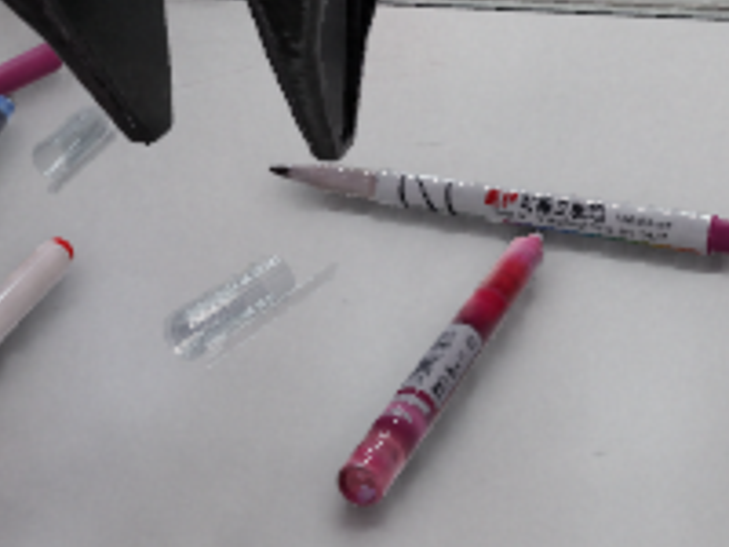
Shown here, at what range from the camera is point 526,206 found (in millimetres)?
346

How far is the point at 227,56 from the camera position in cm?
50.5

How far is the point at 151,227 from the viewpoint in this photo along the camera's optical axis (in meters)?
0.354

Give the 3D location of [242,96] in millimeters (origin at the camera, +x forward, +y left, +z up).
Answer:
(458, 46, 66)

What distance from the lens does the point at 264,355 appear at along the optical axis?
0.289 m

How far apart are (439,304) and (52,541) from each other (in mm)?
119

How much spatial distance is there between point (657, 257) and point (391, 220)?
75mm

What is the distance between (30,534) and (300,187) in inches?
6.74

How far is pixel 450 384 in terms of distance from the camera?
264 millimetres

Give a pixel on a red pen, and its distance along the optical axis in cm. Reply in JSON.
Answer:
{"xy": [369, 475], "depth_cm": 23.3}

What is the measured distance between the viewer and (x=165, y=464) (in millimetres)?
251

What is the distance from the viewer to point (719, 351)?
29.0 centimetres

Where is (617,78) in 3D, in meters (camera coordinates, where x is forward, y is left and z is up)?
(0.475, -0.097, 0.075)

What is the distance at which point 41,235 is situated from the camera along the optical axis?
350 millimetres
